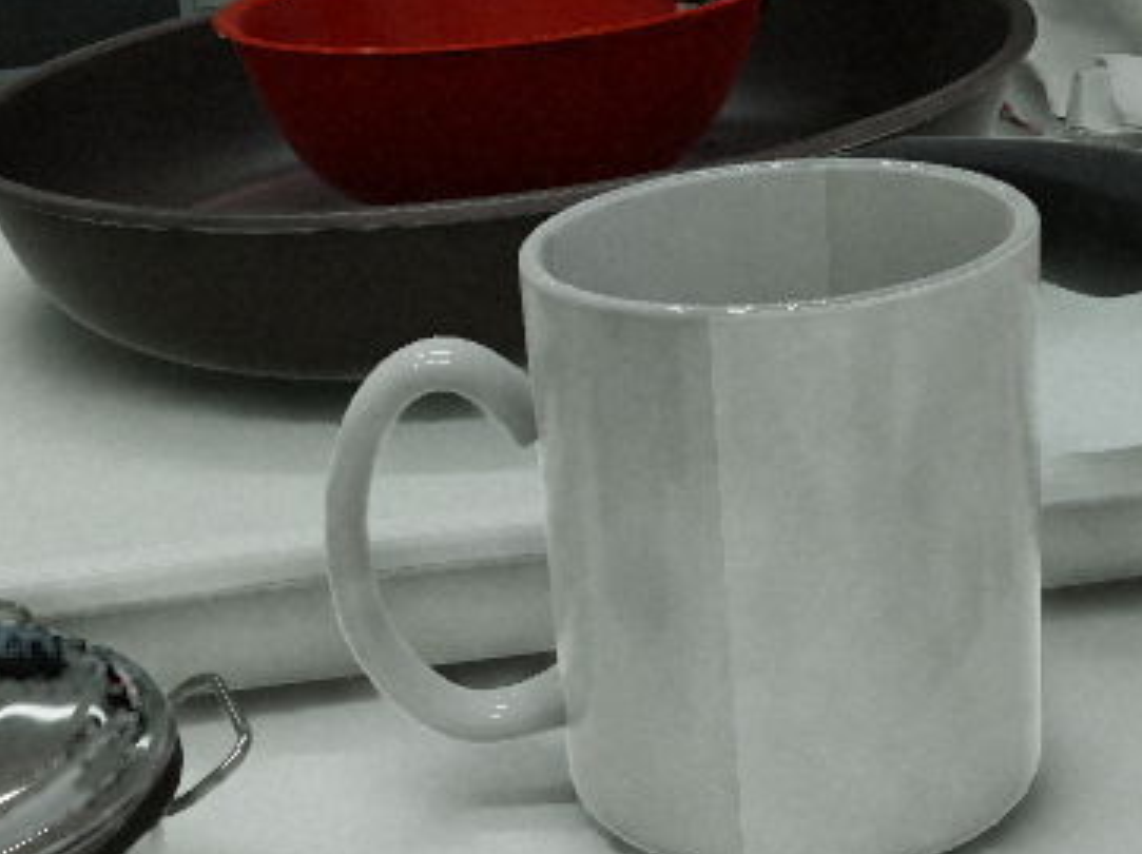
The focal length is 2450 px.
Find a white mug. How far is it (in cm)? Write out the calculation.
Pixel: (817, 415)
Edge pixels: (323, 518), (1039, 518)
Size in the image = 1039 - 323 = 716 px
Actual size ~ 11.6 cm
Distance = focal length * actual size / size in the image = 2450 * 11.6 / 716 = 39.7 cm
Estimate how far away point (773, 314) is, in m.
0.36
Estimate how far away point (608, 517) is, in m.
0.39
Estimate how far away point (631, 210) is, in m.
0.42
